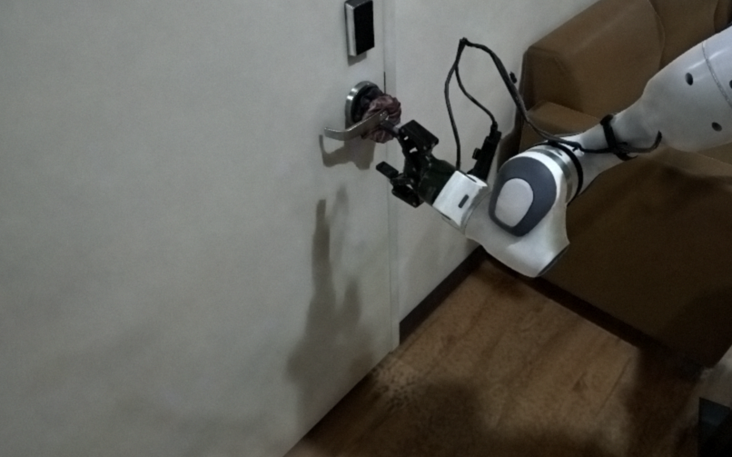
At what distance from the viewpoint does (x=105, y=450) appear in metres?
0.96

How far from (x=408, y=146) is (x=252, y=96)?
0.26m

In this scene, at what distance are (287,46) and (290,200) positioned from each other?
0.30 meters

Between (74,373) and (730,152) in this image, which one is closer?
(74,373)

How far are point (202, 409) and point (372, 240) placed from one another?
532mm

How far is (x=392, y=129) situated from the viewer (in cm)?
84.2

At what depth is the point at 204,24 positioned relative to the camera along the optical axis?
2.333 feet

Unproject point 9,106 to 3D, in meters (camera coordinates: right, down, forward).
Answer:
(-0.397, -0.136, 0.589)

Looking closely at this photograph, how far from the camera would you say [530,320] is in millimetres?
1791

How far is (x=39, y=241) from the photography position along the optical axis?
0.69 meters

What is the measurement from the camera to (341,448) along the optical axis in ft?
4.96

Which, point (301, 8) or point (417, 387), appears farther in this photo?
point (417, 387)

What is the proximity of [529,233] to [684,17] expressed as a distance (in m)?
1.61

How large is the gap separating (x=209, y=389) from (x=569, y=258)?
3.750 ft

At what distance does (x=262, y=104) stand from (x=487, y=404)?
1.16 metres

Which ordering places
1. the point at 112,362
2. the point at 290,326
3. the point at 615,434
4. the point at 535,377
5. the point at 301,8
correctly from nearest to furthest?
the point at 301,8 → the point at 112,362 → the point at 290,326 → the point at 615,434 → the point at 535,377

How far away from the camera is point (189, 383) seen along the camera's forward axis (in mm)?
1041

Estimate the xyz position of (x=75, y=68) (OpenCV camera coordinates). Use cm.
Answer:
(-34.2, -18.9, 61.9)

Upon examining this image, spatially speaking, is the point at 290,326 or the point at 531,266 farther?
the point at 290,326

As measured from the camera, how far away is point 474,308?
1840 mm

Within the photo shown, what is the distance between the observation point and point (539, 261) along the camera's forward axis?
72.2 cm

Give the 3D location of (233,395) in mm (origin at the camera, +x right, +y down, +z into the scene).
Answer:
(-289, 365, 1172)

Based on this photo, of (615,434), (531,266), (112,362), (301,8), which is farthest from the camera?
(615,434)
